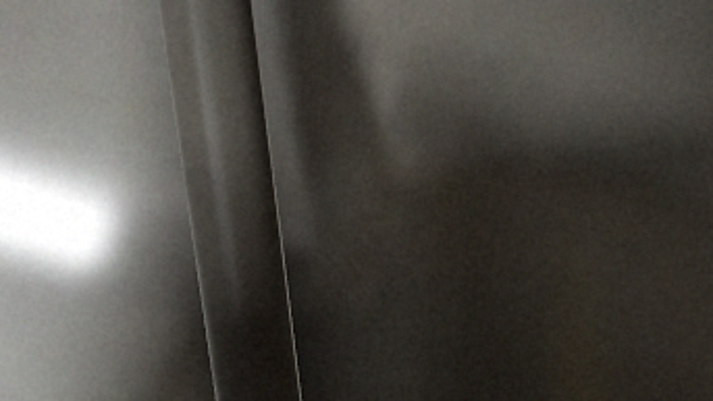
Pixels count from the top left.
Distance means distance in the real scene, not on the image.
| est. distance the spot at (300,69) to the spot at (707,152) | 3.5 cm |
| the spot at (375,183) range from camera | 9.8 cm |
| the spot at (167,40) z-depth | 7.8 cm |
| the spot at (154,161) range from camera | 9.7 cm |
| depth of the spot at (371,219) | 9.8 cm |
| the spot at (707,152) depth (from camera) | 9.7 cm |
| the spot at (300,69) z distance from camera | 9.5 cm |
| the spot at (119,302) depth from viewpoint | 10.0 cm |
